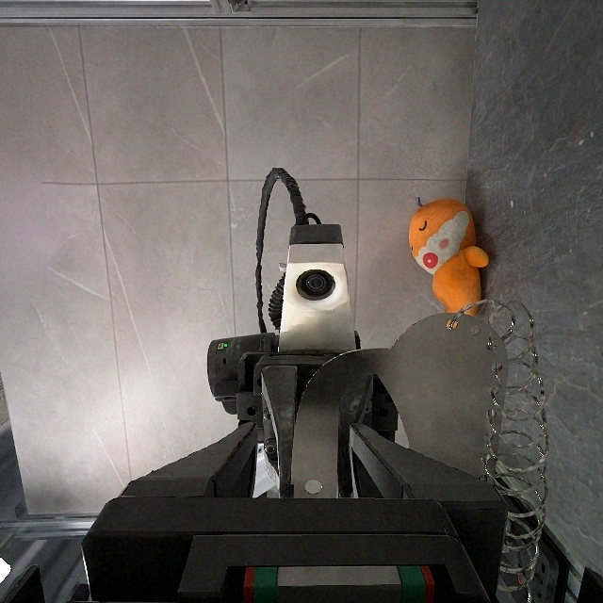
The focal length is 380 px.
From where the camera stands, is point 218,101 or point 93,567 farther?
point 218,101

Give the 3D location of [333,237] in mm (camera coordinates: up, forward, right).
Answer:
(35, 211, 18)

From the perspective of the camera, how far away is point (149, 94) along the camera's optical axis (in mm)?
698

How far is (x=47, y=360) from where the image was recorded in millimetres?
800

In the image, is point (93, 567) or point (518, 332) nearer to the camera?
point (93, 567)

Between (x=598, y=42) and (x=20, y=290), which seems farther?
(x=20, y=290)

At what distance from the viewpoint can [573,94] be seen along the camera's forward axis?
1.317 feet

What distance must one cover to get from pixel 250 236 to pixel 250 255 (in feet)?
0.129

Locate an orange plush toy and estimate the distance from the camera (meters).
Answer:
[437,226], 0.601 meters

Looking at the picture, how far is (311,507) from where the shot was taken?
0.074 meters

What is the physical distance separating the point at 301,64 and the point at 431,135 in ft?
0.904

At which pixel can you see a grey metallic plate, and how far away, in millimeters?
[415,375], 150 millimeters

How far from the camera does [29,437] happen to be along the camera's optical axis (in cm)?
83.7

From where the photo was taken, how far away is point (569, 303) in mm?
414

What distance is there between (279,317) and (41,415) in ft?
2.686

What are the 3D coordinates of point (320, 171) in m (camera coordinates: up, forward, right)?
(0.253, 0.731, 0.037)

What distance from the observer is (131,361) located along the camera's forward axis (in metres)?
0.803

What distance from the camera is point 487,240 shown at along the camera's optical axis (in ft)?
1.921

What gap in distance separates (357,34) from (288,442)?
0.753m
